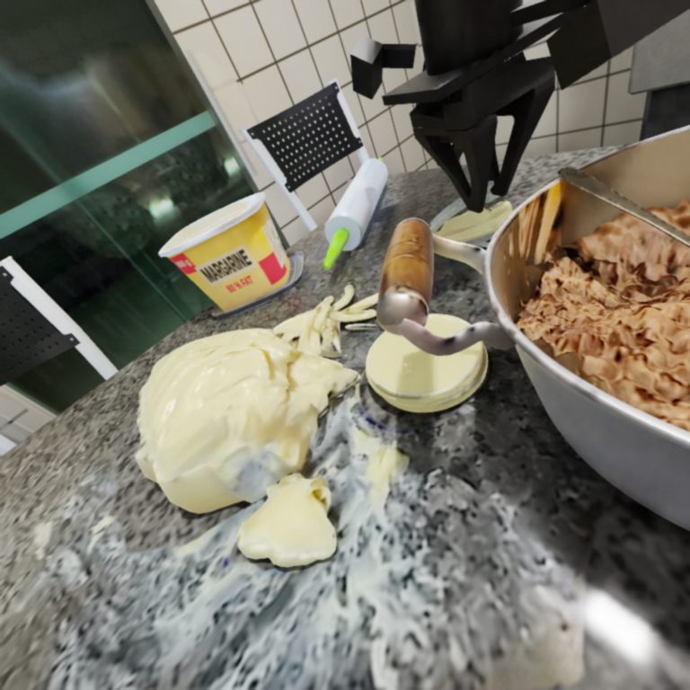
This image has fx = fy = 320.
> Distance of the rolling pin located at (371, 174) relative to the metal pot located at (620, 454), in mm? Reply in plain English.
I'd say 466 millimetres.
> Give the depth of the metal pot located at (620, 454) relative to the camera. Report lengths in mm. Reply in plain English.
Roughly 98 millimetres from the viewpoint.
> What distance is the chair located at (66, 340) from the camera at, in mm? Reply in plain English.
Roughly 668 millimetres.
> Tell me how far into the scene the small yellow dough scrap located at (297, 540) sits, measured from the camera. Report lengths in mm. Reply in plain English.
Around 153 millimetres.
> Which has more distance from the camera: the yellow margarine tub located at (248, 244) or the rolling pin located at (371, 174)? Reply in plain English.
Probably the rolling pin.
> What distance is the spot at pixel (160, 571) from the camera at, in mm? Reply in plain English.
186 millimetres.
> does the camera sit more than 70 millimetres from the spot at pixel (624, 687)
Yes.
